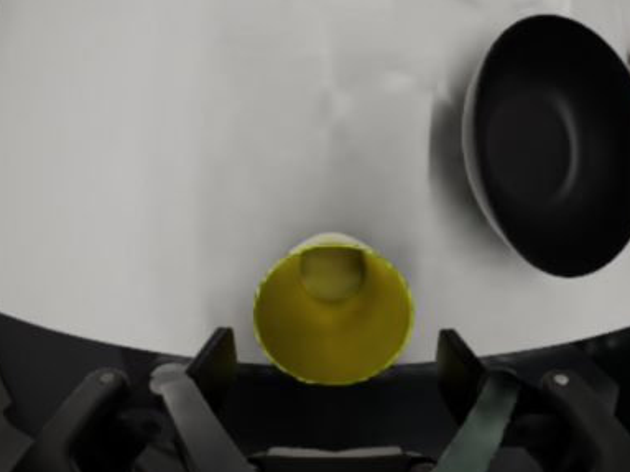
Checking pixel (x=196, y=28) against pixel (x=412, y=415), the farther from the camera turns out to be pixel (x=412, y=415).
The range from the camera to the yellow cup located at (x=356, y=310) is 8.2 inches.
Pixel (x=61, y=161) has a depth from the camera of 8.7 inches.
For pixel (x=163, y=247) versus pixel (x=510, y=64), the deeper object is pixel (x=163, y=247).
In the real scene, the black bowl located at (x=551, y=178) and the yellow cup located at (x=356, y=310) are separated by 7.5 inches, point to point.
Pixel (x=5, y=125) lies at roughly 8.5 inches from the camera.
The black bowl located at (x=551, y=178) lies at roughly 7.9 inches from the camera.
